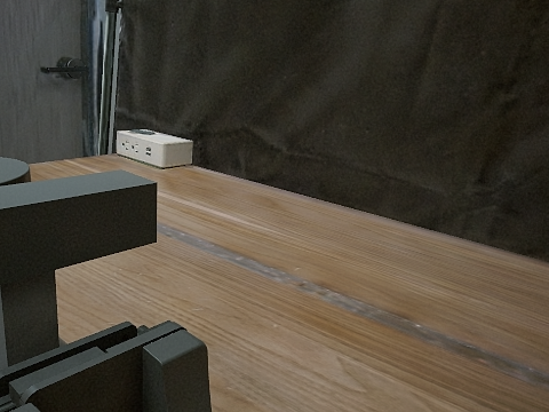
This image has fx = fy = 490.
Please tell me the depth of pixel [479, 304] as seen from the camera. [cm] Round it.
47

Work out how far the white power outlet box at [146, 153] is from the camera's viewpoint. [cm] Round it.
87

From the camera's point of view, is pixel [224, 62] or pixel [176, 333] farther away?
pixel [224, 62]

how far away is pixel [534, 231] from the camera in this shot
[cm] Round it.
61

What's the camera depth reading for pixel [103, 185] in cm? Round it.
18

